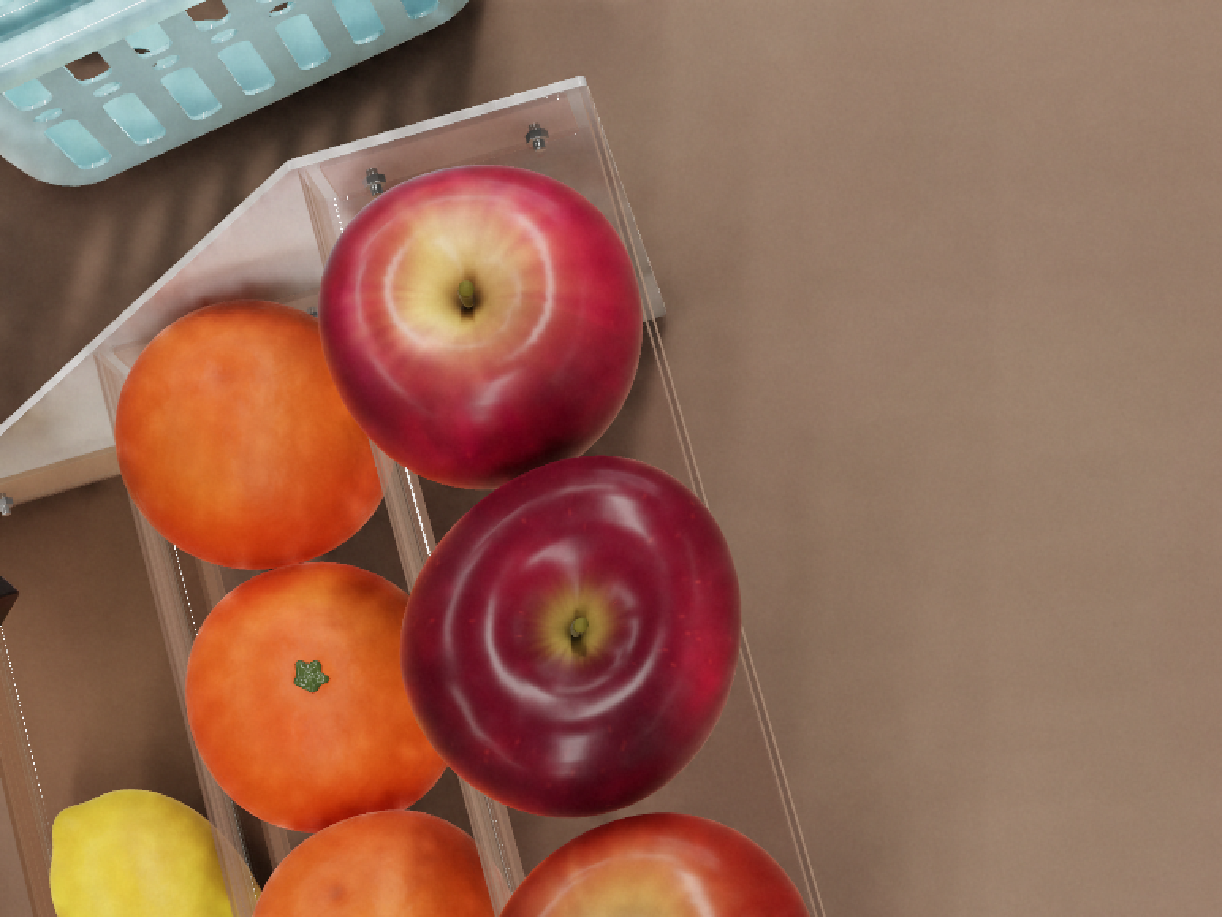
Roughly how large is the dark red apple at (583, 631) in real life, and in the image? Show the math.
Real span ≈ 8.4 cm
Edge pixels: (449, 766), (707, 508)
Span in pixels = sqrt((707 - 449)^2 + (766 - 508)^2) = 365 px
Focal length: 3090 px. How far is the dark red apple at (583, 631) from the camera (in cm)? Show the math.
Distance from the camera = focal length * real span / span in pixels = 3090 * 8.4 / 365 = 71.1 cm
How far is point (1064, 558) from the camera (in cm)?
97.8
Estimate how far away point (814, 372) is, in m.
0.993
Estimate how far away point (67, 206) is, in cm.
101.6
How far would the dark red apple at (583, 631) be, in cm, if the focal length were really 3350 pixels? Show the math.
Distance from the camera = focal length * real span / span in pixels = 3350 * 8.4 / 365 = 77.1 cm
